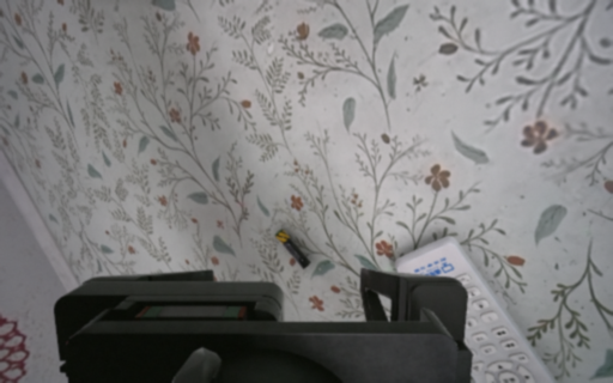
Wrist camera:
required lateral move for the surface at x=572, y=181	right
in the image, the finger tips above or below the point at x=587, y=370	above
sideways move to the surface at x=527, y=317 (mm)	right 173
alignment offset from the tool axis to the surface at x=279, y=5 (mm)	left 10; up 194
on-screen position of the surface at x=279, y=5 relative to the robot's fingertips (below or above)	above
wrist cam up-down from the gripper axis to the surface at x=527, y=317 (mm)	down 42
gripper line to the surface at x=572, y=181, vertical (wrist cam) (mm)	up 60
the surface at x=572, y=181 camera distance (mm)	188
